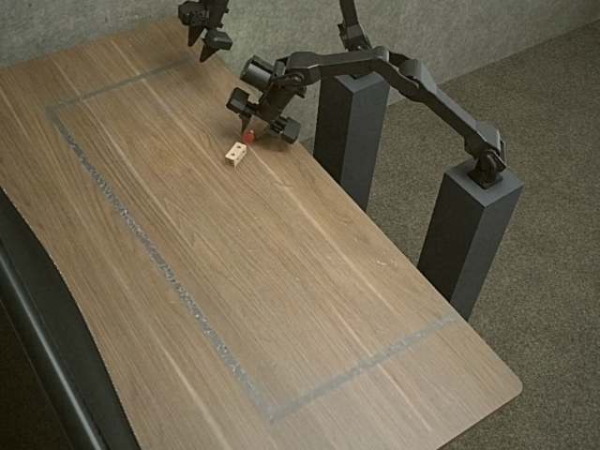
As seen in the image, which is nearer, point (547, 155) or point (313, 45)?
point (313, 45)

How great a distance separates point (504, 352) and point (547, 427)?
0.882 feet

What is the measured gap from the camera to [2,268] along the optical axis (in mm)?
622

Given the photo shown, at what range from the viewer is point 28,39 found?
2.003 metres

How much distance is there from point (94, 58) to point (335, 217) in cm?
85.0

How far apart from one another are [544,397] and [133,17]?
1.678 metres

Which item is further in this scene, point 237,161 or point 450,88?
point 450,88

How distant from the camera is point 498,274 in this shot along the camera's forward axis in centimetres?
260.0

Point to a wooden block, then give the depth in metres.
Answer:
(236,157), 1.793 metres

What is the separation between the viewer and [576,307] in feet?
8.284

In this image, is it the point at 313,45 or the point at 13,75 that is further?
the point at 313,45

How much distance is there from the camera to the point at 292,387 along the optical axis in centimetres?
142.7

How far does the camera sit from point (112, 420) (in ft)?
2.265

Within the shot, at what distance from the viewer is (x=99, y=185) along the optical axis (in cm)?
174.1

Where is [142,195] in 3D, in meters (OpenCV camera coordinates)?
(-0.367, -0.069, 1.728)

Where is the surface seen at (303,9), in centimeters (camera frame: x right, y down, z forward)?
(1.1, -72.5, 250.7)

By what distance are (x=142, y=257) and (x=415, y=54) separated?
5.940 feet

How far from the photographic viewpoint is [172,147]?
1.839 metres
